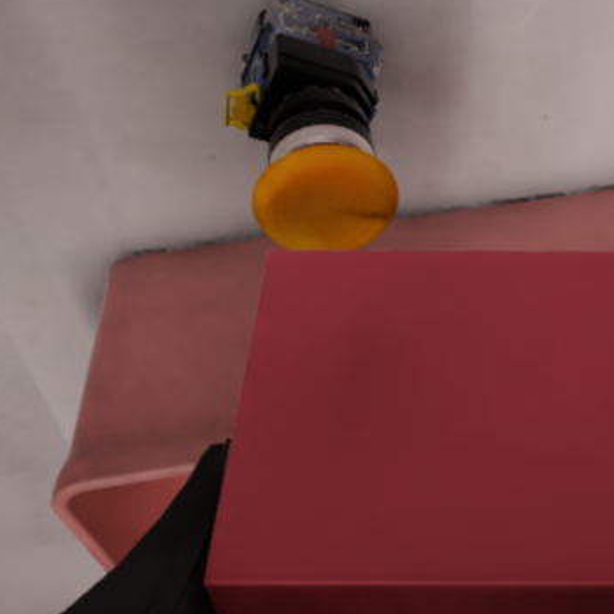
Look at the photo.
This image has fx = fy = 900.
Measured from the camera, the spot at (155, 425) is 28.8 cm away.
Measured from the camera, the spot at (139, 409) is 29.4 cm away.
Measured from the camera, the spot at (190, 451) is 27.7 cm away.
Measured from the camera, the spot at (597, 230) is 31.9 cm away.
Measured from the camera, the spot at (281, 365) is 13.5 cm away.
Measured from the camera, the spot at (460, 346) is 13.3 cm away.
